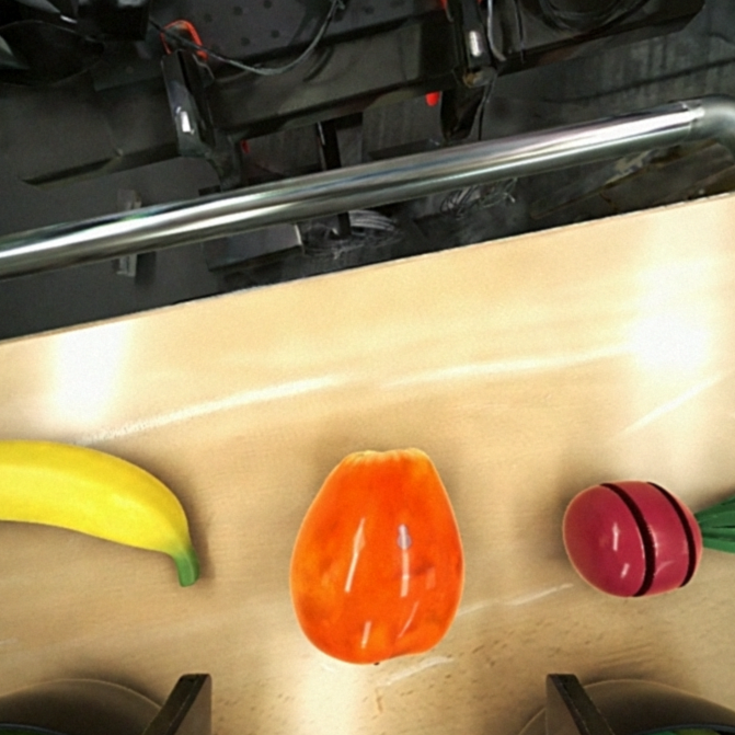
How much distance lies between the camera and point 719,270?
260 mm

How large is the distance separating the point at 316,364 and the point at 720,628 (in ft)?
0.844

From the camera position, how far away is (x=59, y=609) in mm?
264

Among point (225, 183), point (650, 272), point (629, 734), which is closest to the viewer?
point (629, 734)

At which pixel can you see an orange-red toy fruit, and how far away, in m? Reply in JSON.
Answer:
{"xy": [352, 588], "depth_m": 0.188}

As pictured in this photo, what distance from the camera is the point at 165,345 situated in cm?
26.2

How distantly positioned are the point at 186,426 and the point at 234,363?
0.042 m

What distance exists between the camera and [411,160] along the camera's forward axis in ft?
0.921

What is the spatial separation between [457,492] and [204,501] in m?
0.133

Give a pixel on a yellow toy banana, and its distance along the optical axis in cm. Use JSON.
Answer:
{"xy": [124, 494], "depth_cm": 23.1}

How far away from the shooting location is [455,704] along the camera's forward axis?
10.37 inches

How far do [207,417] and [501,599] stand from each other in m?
0.182

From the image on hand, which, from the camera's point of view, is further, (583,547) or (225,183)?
(225,183)

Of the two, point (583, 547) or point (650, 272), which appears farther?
point (650, 272)

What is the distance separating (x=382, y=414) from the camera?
26.2cm

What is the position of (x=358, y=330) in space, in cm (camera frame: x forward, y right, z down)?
(26.1, -0.5, -2.0)

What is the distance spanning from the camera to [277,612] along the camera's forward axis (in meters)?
0.263

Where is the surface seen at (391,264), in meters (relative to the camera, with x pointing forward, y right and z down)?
(0.261, 0.013, -0.055)

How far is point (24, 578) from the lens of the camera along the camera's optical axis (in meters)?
0.264
